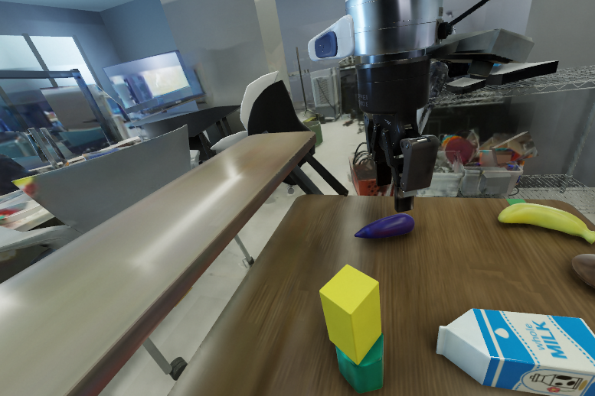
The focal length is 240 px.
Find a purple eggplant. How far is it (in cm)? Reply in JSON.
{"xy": [380, 228], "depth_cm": 33.7}
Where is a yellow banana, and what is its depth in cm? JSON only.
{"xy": [518, 210], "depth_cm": 32.7}
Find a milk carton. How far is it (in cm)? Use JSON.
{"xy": [555, 358], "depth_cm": 16.6}
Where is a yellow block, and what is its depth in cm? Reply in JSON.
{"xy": [351, 308], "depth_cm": 15.4}
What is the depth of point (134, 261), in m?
0.175
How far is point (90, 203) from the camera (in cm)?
63.3
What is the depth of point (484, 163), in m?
1.474
